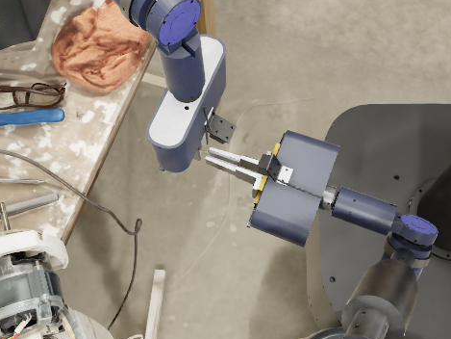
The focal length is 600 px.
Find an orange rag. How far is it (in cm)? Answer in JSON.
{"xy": [117, 45], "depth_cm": 96.9}
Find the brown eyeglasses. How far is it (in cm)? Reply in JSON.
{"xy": [8, 96], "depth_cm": 97.6}
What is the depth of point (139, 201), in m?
1.789
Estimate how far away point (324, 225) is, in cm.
133.1
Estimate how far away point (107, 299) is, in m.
1.687
